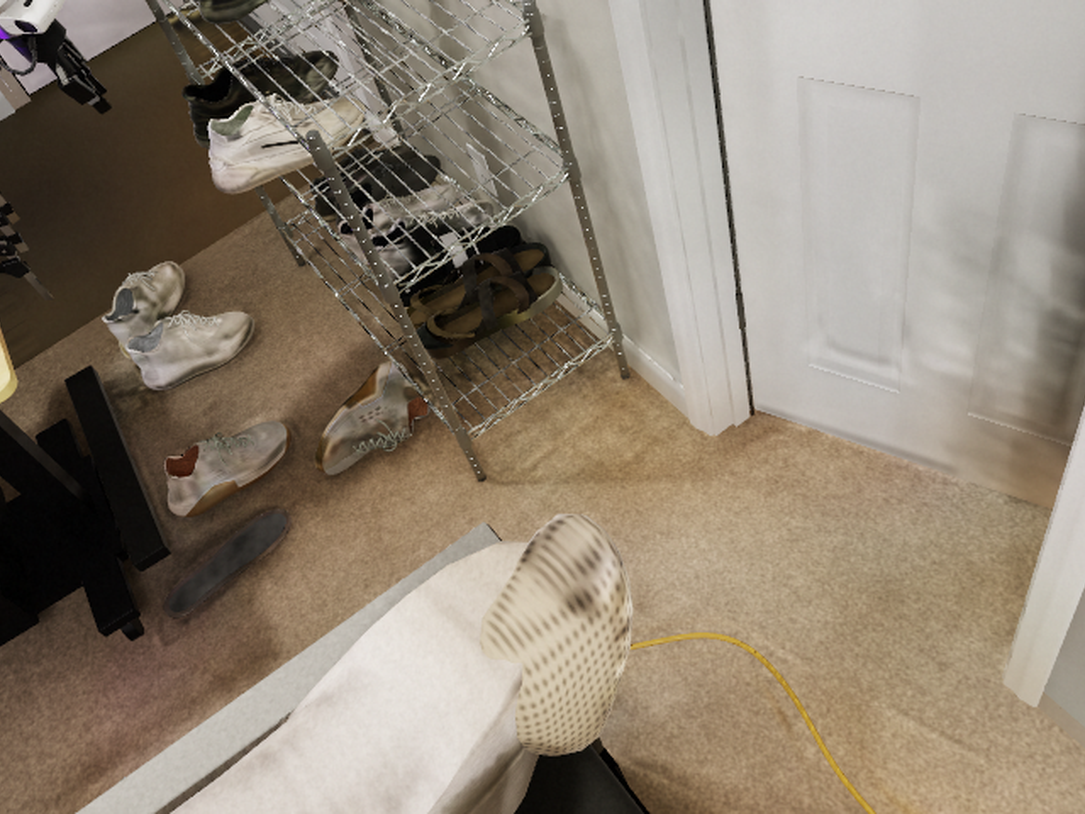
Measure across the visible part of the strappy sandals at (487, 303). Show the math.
Actual span ≈ 10.4 cm
Edges: (478, 284), (501, 330)
Apparent span = √((501 - 478)² + (330 - 284)²) = 51 px
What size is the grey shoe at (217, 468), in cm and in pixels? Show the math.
Actual span ≈ 28.4 cm
Edges: (168, 493), (290, 432)
Apparent span = √((290 - 168)² + (493 - 432)²) = 136 px
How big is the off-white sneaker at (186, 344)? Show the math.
Actual span ≈ 28.0 cm
Edges: (139, 366), (250, 317)
Apparent span = √((250 - 139)² + (366 - 317)²) = 121 px
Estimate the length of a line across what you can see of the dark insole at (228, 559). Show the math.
Actual span ≈ 31.0 cm
Edges: (164, 608), (289, 514)
Apparent span = √((289 - 164)² + (608 - 514)²) = 156 px
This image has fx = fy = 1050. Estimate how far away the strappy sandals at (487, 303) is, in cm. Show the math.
Depth = focal length × actual span / apparent span = 1050 × 10.4 / 51 = 214.1 cm
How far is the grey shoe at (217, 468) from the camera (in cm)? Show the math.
Depth = focal length × actual span / apparent span = 1050 × 28.4 / 136 = 219.3 cm
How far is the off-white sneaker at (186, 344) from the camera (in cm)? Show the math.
Depth = focal length × actual span / apparent span = 1050 × 28.0 / 121 = 243.0 cm
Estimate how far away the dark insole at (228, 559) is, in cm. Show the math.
Depth = focal length × actual span / apparent span = 1050 × 31.0 / 156 = 208.7 cm
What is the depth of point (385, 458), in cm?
223.7
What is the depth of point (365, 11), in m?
2.34
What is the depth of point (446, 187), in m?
2.42
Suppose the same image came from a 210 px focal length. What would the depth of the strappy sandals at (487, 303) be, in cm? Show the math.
Depth = focal length × actual span / apparent span = 210 × 10.4 / 51 = 42.8 cm
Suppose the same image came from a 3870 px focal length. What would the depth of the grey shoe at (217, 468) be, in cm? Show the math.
Depth = focal length × actual span / apparent span = 3870 × 28.4 / 136 = 808.1 cm
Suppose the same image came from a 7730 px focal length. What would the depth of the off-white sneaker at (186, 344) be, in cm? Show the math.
Depth = focal length × actual span / apparent span = 7730 × 28.0 / 121 = 1788.8 cm
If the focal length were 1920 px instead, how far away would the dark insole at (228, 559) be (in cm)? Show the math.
Depth = focal length × actual span / apparent span = 1920 × 31.0 / 156 = 381.5 cm
